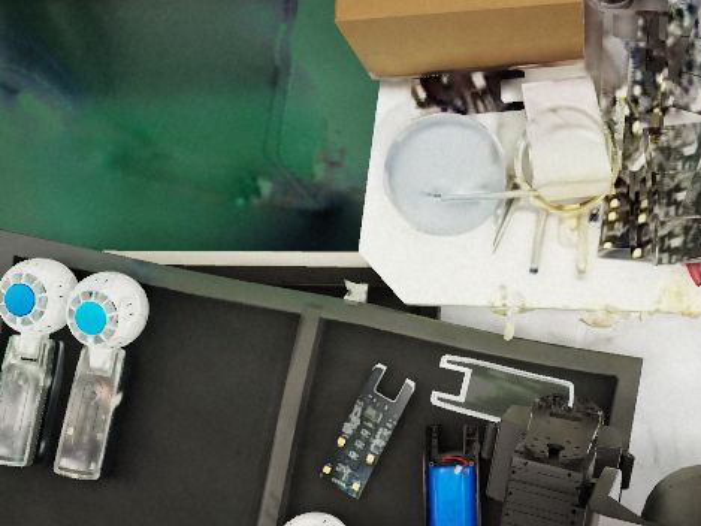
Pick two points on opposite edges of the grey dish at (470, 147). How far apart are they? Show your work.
Actual size ≈ 10.7 cm
Edge pixels: (381, 174), (506, 174)
Size in pixels = 506 - 381 = 125 px
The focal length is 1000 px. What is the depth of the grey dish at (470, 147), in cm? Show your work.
Distance from the camera = focal length × actual size / size in pixels = 1000 × 10.7 / 125 = 85.6 cm
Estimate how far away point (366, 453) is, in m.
0.830
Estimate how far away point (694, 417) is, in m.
0.881
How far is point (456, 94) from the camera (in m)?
0.870
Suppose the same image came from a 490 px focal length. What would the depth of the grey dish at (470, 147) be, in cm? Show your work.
Distance from the camera = focal length × actual size / size in pixels = 490 × 10.7 / 125 = 41.9 cm
